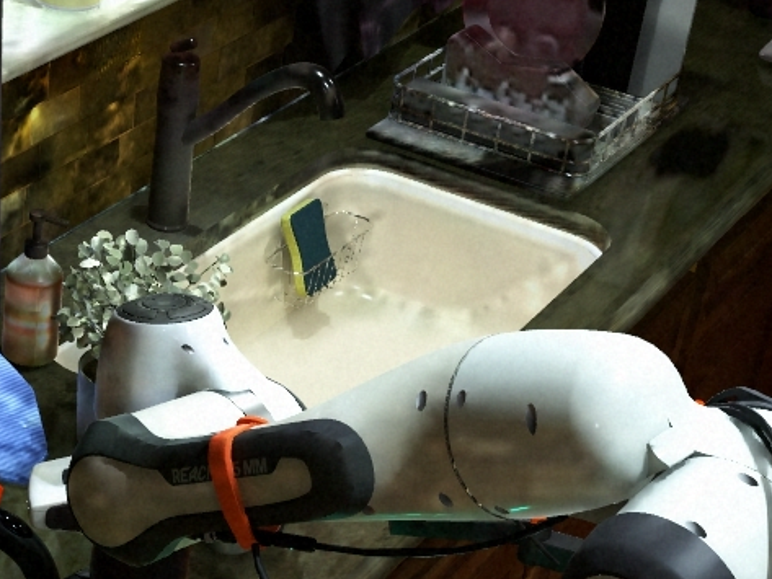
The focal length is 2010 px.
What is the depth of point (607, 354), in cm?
109.2
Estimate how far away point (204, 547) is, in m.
1.967
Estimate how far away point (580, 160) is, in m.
2.706
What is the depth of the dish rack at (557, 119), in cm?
288.9
